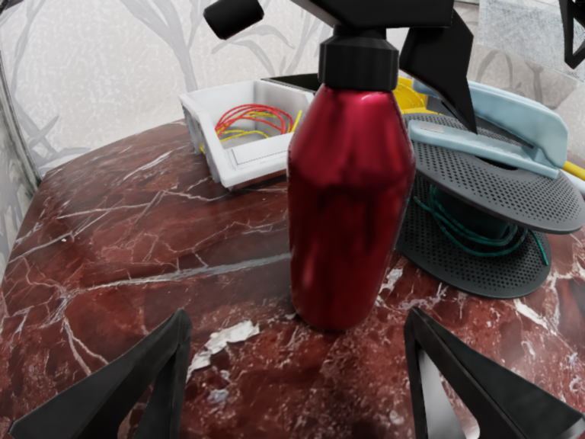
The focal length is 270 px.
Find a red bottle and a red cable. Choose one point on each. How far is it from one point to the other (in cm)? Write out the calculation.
Red bottle: pixel (364, 174), depth ≈ 7.8 cm
Red cable: pixel (283, 129), depth ≈ 27.3 cm
Offset in the image plane ≈ 8.8 cm
Depth offset = 27.3 − 7.8 = 19.5 cm
Distance = √(offset in the image plane² + depth offset²) = √(8.8² + 19.5²) = 21.4 cm
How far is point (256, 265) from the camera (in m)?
0.182
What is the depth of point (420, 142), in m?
0.179
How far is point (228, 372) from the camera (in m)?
0.122
